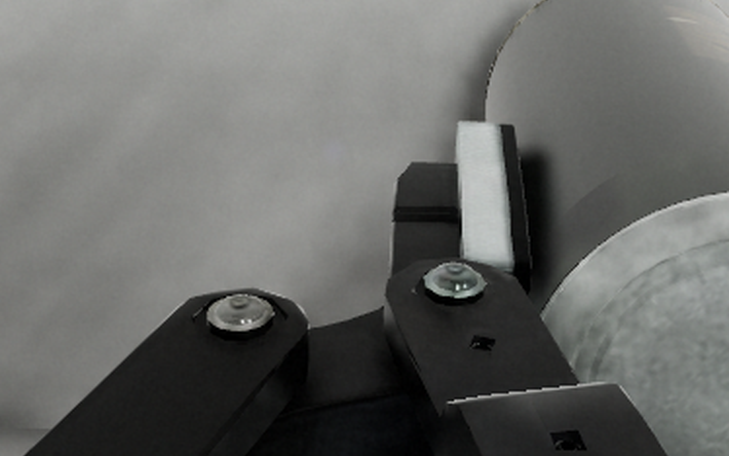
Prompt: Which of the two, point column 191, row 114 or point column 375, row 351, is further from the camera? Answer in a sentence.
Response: For point column 191, row 114 versus point column 375, row 351, the deeper object is point column 191, row 114.

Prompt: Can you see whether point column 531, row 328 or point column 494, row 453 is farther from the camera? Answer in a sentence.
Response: In terms of distance to the camera, between point column 531, row 328 and point column 494, row 453 the larger belongs to point column 531, row 328.

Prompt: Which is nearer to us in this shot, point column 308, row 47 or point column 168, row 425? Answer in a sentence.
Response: Of the two, point column 308, row 47 and point column 168, row 425, the one nearest the camera is point column 168, row 425.

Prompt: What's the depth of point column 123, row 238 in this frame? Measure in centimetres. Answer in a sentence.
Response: From the viewpoint of this photo, point column 123, row 238 is 23.8cm away.

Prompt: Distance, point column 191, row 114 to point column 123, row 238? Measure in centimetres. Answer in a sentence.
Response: Measured point to point, point column 191, row 114 and point column 123, row 238 are 2.5cm apart.

